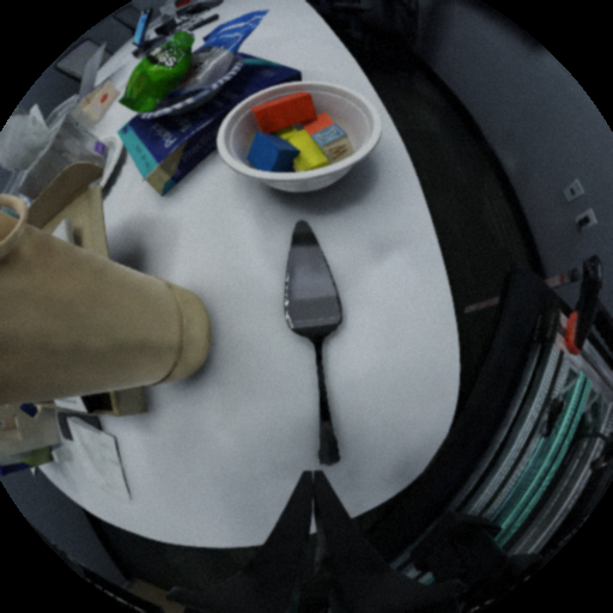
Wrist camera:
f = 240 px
[INFO] camera depth of the surface at x=198, y=496: 19.2 centimeters
[INFO] distance camera to the green bag seen at x=139, y=95: 16.9 centimeters
[INFO] camera range to the white flat sheet seen at x=99, y=457: 19.8 centimeters
[INFO] foreground pick, the surface at x=516, y=143 vs the red block seen at x=301, y=108: The red block seen at x=301, y=108
[INFO] measured depth of the metal cake server seen at x=305, y=279: 20.5 centimeters
[INFO] the surface at x=466, y=321 vs the surface at x=66, y=292 closest: The surface at x=66, y=292
